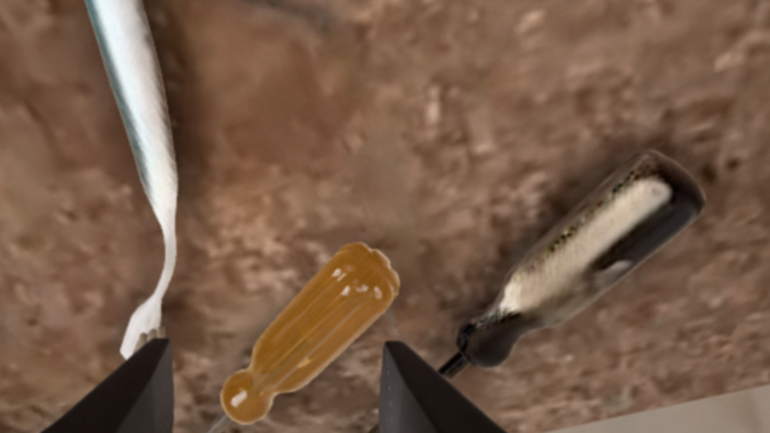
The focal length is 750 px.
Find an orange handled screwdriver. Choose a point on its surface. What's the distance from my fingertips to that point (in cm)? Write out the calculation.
Where the fingertips would meet: pixel (276, 373), depth ≈ 11.4 cm
Orange handled screwdriver: pixel (315, 344), depth ≈ 17.4 cm
Ahead = object depth − fingertip depth = 17.4 − 11.4 = 6.0 cm
Right of the fingertips ≈ 0.9 cm
Down from the fingertips ≈ 1.1 cm
Distance = √(ahead² + right² + down²) = √(6.0² + 0.9² + 1.1²) = 6.2 cm
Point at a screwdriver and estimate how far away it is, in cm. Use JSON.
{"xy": [647, 211], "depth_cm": 15.2}
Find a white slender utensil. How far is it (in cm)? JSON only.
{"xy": [115, 21], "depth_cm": 13.8}
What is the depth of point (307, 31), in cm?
14.9
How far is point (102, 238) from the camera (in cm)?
18.0
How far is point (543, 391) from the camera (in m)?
0.214
